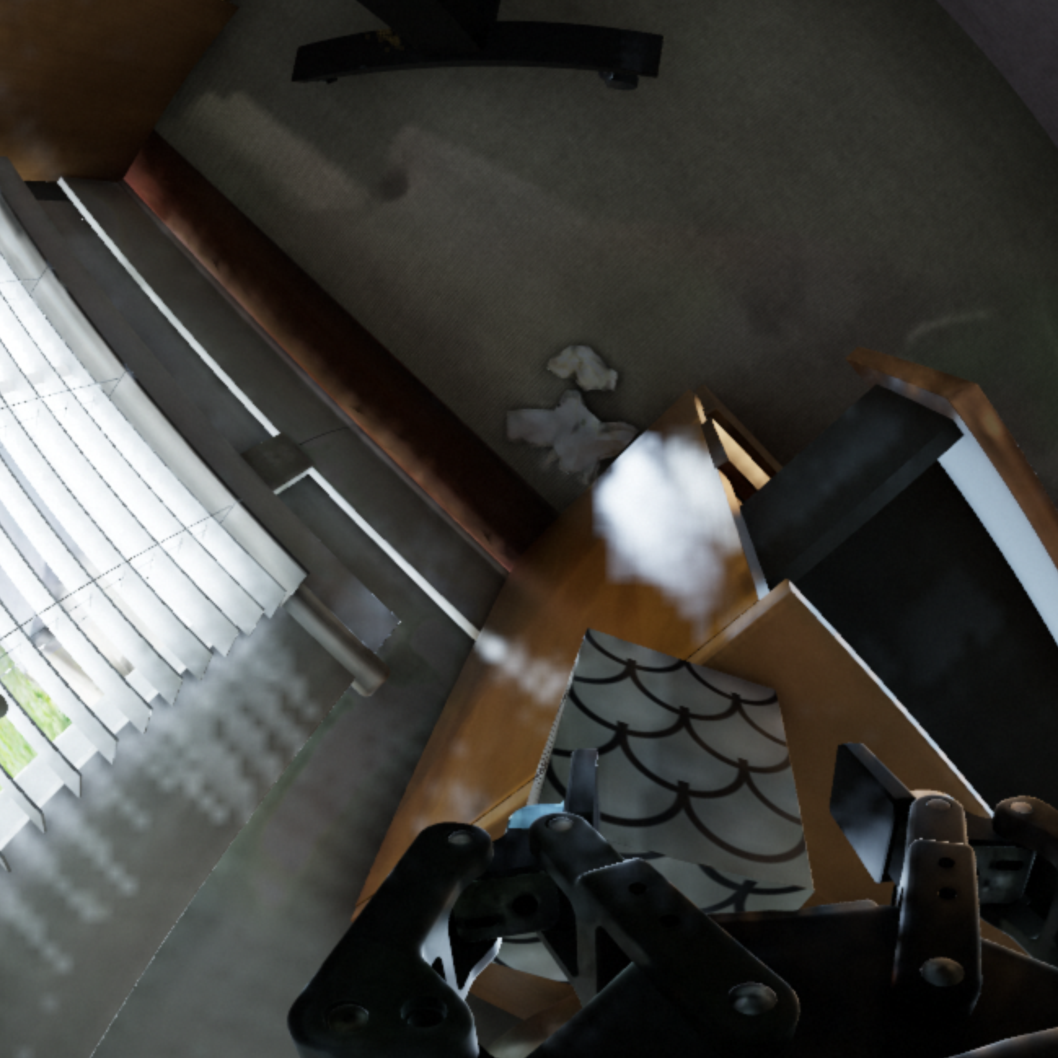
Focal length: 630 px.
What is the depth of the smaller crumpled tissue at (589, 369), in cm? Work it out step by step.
True size ≈ 10.9 cm
Edges: (557, 354), (616, 383)
Apparent size = sqrt((616 - 557)^2 + (383 - 354)^2) = 66 px
Depth = focal length * true size / apparent size = 630 * 10.9 / 66 = 104.0 cm
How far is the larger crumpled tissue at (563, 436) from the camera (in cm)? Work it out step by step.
True size ≈ 12.2 cm
Edges: (547, 464), (584, 402)
Apparent size = sqrt((584 - 547)^2 + (464 - 402)^2) = 72 px
Depth = focal length * true size / apparent size = 630 * 12.2 / 72 = 106.8 cm
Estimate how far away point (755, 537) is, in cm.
44.3
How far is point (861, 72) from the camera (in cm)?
74.4
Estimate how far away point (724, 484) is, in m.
0.52
